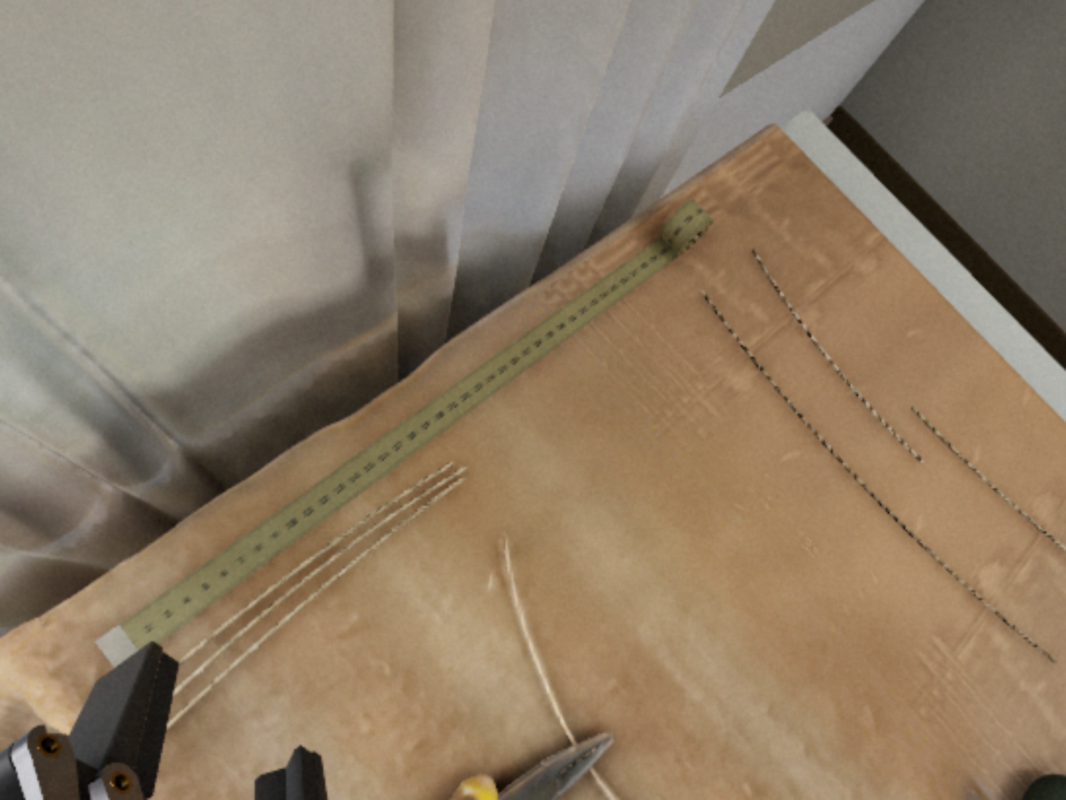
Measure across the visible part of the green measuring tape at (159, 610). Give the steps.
Actual size ≈ 42.3 cm
Opposite edges: (107, 656), (707, 212)
Size in pixels = √((707 − 107)² + (656 − 212)²) = 746 px
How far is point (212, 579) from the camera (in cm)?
30.7
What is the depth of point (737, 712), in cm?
34.6
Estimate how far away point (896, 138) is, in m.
1.392
